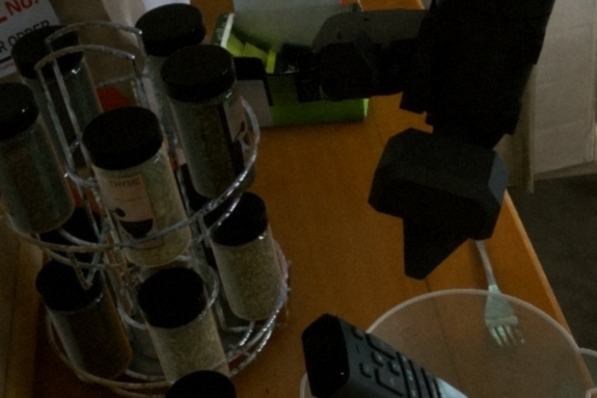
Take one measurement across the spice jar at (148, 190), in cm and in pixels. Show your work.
Real size ≈ 4.3 cm
Edge pixels: (106, 204), (176, 182)
Size in the image = √((176 - 106)² + (204 - 182)²) = 73 px
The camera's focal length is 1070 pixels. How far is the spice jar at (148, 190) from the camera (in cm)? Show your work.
Distance from the camera = focal length × real size / size in the image = 1070 × 4.3 / 73 = 63.0 cm
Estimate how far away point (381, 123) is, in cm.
95.6
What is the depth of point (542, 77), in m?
2.055
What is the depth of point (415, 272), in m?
0.591
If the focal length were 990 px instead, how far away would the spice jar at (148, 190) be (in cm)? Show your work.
Distance from the camera = focal length × real size / size in the image = 990 × 4.3 / 73 = 58.3 cm
